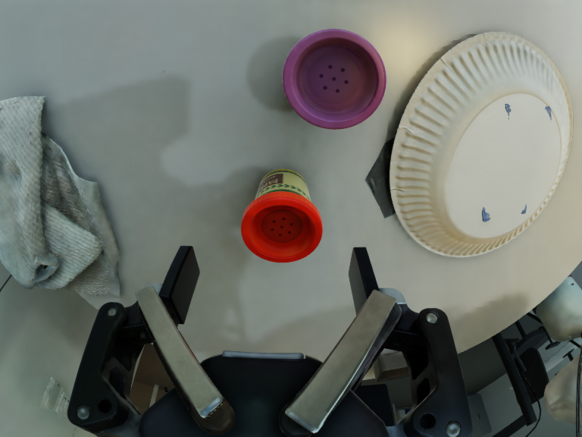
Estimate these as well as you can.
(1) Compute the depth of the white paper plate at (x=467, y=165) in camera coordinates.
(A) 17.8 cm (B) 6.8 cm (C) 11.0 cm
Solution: A
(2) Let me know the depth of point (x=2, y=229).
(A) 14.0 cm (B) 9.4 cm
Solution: A
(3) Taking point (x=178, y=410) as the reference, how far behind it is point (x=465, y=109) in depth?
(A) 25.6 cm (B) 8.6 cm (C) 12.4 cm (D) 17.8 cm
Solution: B
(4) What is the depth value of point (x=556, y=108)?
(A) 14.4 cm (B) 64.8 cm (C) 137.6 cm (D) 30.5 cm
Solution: A
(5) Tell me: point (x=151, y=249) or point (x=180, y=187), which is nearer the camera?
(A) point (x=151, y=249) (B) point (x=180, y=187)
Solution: B
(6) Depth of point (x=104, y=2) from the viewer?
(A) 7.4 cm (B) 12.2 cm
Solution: B
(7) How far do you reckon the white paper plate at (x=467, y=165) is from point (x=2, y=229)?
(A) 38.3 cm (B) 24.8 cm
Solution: A
